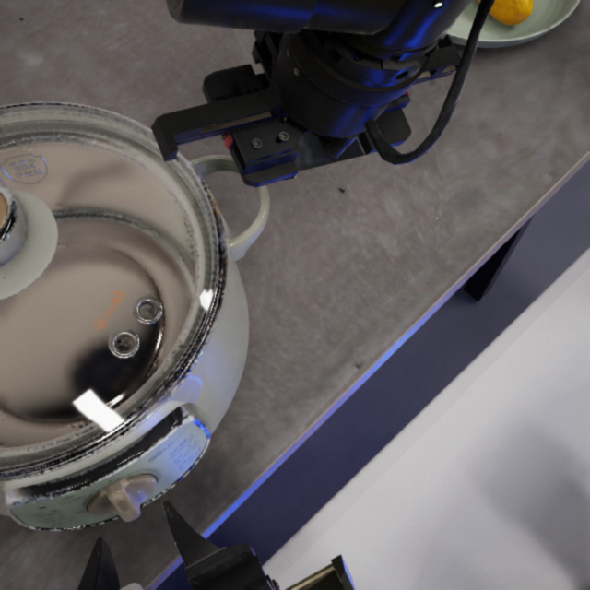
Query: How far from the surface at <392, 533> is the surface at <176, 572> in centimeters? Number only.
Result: 80.7
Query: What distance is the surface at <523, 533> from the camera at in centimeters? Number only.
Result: 43.3
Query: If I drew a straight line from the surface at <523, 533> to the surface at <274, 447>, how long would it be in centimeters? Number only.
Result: 17.4
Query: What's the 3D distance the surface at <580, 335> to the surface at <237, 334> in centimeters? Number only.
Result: 26.1
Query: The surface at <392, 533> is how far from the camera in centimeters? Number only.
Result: 43.6
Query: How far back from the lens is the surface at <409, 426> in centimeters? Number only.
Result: 47.0
